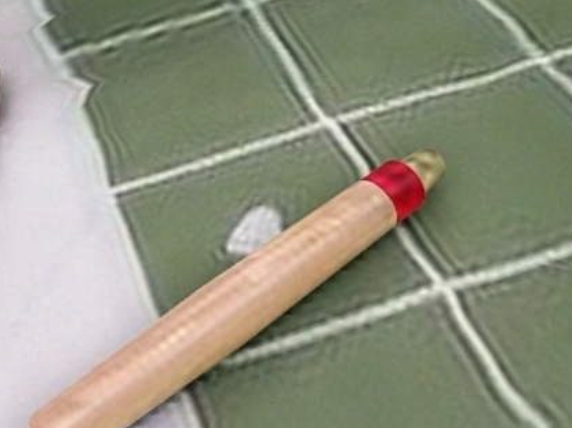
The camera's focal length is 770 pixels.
How far back is the surface at (58, 175) relative to the surface at (518, 359), as seen by the camera, in cm? Tell me briefly.
Answer: The surface at (58, 175) is farther by 3 cm.
What's the depth to the wooden stick near (346, 218), in cm? Tell me briefly.
Answer: 14 cm.
What is the direct line distance between the wooden stick near (346, 218) and the surface at (109, 236), in cm? Tell me briefly.
Answer: They're about 5 cm apart.
Is the surface at (330, 391) more distant from the camera than 6 cm?
Answer: yes
